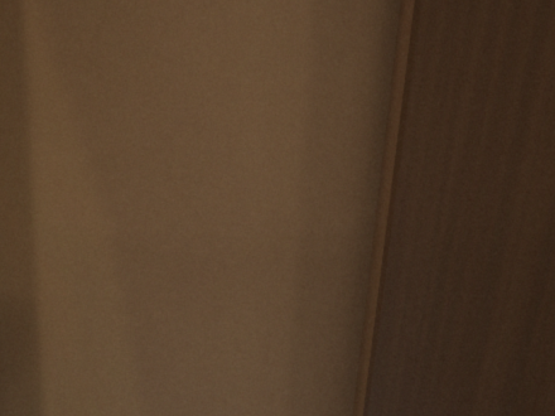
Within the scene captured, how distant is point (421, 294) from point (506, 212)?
0.082 feet

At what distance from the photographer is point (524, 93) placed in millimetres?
161

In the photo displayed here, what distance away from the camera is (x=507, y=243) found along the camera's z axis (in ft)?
0.592

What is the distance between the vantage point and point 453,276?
0.185m

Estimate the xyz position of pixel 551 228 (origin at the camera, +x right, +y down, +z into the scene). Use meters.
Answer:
(0.053, 0.004, 0.178)

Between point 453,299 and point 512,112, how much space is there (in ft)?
0.144

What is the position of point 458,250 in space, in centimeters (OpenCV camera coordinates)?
(3.5, 0.8, 18.1)

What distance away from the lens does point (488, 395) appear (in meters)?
0.204

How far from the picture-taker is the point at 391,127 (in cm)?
17.7

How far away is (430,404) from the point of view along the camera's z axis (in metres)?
0.206

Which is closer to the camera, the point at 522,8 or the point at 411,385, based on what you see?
the point at 522,8

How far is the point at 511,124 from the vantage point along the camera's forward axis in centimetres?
16.5

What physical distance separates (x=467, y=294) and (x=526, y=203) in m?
0.024

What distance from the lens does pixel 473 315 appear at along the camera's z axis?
0.627ft

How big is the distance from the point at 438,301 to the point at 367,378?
0.026 metres

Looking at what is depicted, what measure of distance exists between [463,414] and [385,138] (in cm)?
6.7

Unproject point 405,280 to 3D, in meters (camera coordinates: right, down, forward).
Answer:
(0.026, 0.014, 0.186)

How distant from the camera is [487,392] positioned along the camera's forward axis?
8.03 inches
